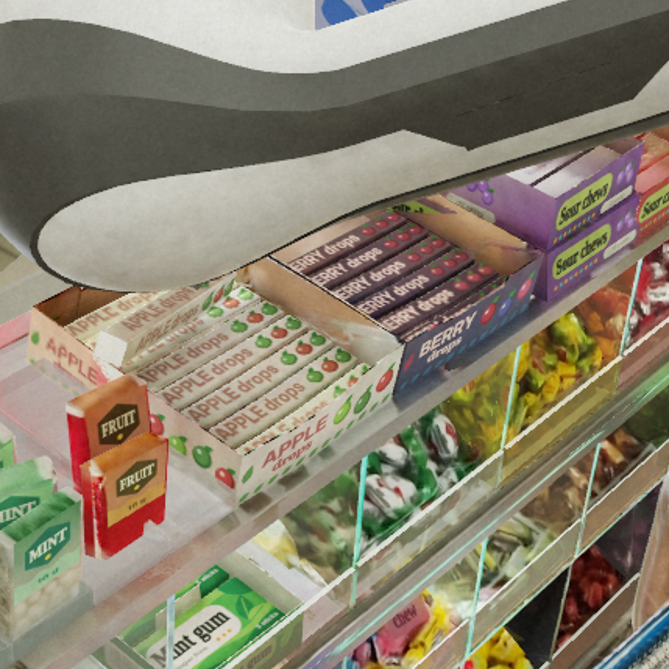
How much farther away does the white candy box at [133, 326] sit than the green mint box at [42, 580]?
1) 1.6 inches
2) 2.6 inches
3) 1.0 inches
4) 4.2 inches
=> 4
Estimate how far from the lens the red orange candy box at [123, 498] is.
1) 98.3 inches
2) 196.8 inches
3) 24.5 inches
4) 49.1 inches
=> 3
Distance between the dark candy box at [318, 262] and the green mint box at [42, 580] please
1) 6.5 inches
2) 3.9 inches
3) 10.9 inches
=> 3
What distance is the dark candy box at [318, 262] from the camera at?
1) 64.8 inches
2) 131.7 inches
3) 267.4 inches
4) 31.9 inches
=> 4
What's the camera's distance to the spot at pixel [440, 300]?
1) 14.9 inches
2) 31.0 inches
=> 2
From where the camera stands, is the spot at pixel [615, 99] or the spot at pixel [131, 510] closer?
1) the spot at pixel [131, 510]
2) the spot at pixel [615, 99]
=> 2
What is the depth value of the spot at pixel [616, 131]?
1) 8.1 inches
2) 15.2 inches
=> 2
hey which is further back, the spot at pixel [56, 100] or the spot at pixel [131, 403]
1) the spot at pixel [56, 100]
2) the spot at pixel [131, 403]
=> 2
